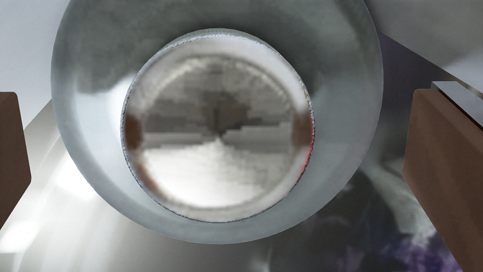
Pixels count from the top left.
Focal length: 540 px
* **range to the spot at 221,2 from gripper tips (centimetres):** 3.3
* **forward gap from fingertips along the approach axis to the spot at 62,59 (centimetres):** 3.1
* **fingers-to-spot at 58,65 vertical offset, tool frame (centimetres):** 0.2 up
